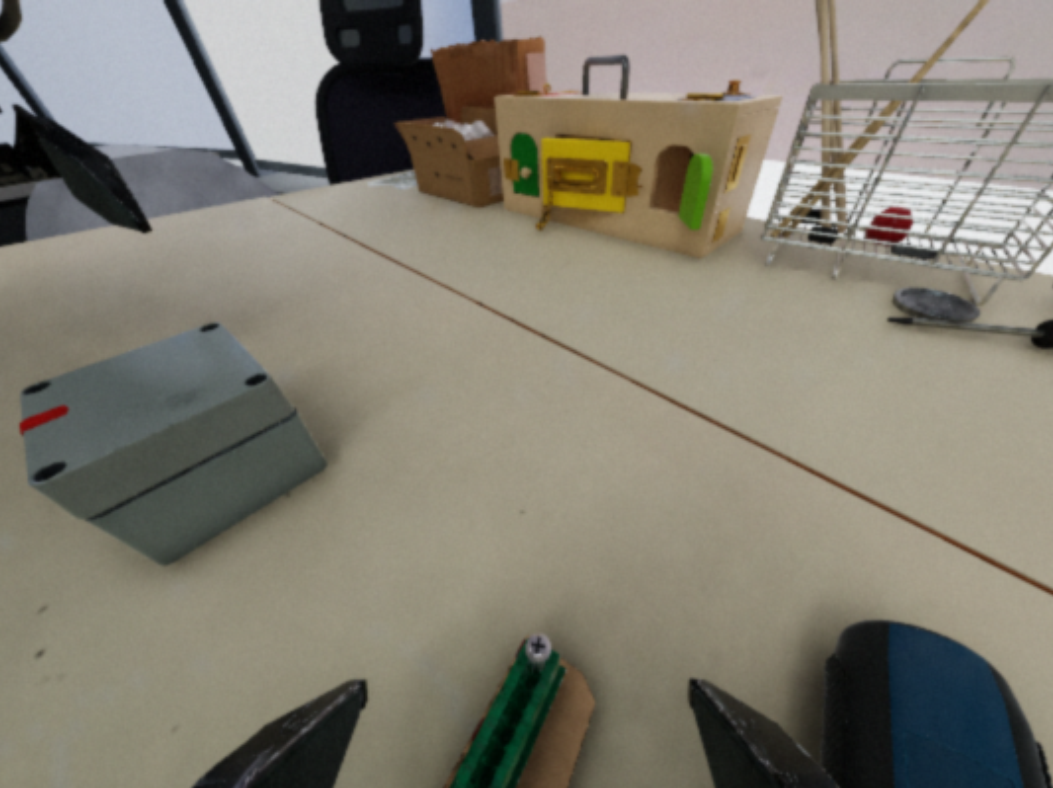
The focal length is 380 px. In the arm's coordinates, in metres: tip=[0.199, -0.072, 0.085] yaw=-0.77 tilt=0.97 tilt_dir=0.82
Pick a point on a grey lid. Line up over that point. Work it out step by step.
Grey lid: pixel (115, 441)
Where the gripper would land: (537, 726)
Gap right in the picture ≈ -0.151 m
Gap up in the picture ≈ 0.071 m
Picture right, in the arm's axes = (cos(yaw), sin(yaw)) = (cos(-0.77), sin(-0.77)) = (0.718, -0.696)
Picture up, in the arm's axes = (-sin(yaw), cos(yaw)) = (0.696, 0.718)
Move = gap right · picture right + gap up · picture up = -0.151 · (0.718, -0.696) + 0.071 · (0.696, 0.718) = (-0.059, 0.156) m
New position = tip + move = (0.199, -0.072) + (-0.059, 0.156) = (0.140, 0.084) m
Distance to move = √((-0.059)² + 0.156²) = 0.167 m
Lined up to begin with (within 0.02 m)? 0.167 ≥ 0.02, so no
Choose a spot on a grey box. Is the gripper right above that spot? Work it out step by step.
Grey box: pixel (147, 522)
Where the gripper would land: (537, 726)
Gap right in the picture ≈ -0.153 m
Gap up in the picture ≈ 0.059 m
Picture right, in the arm's axes = (cos(yaw), sin(yaw)) = (cos(-0.77), sin(-0.77)) = (0.718, -0.696)
Picture up, in the arm's axes = (-sin(yaw), cos(yaw)) = (0.696, 0.718)
Move = gap right · picture right + gap up · picture up = -0.153 · (0.718, -0.696) + 0.059 · (0.696, 0.718) = (-0.069, 0.149) m
New position = tip + move = (0.199, -0.072) + (-0.069, 0.149) = (0.130, 0.077) m
Distance to move = √((-0.069)² + 0.149²) = 0.164 m
Lined up (within 0.02 m)? 0.164 ≥ 0.02, so no
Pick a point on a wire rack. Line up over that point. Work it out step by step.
Wire rack: pixel (921, 91)
Where the gripper would land: (537, 726)
Gap right in the picture ≈ 0.266 m
Gap up in the picture ≈ 0.316 m
Picture right, in the arm's axes = (cos(yaw), sin(yaw)) = (cos(-0.77), sin(-0.77)) = (0.718, -0.696)
Picture up, in the arm's axes = (-sin(yaw), cos(yaw)) = (0.696, 0.718)
Move = gap right · picture right + gap up · picture up = 0.266 · (0.718, -0.696) + 0.316 · (0.696, 0.718) = (0.411, 0.042) m
New position = tip + move = (0.199, -0.072) + (0.411, 0.042) = (0.610, -0.030) m
Distance to move = √(0.411² + 0.042²) = 0.413 m
Lined up to begin with (within 0.02 m)? 0.413 ≥ 0.02, so no
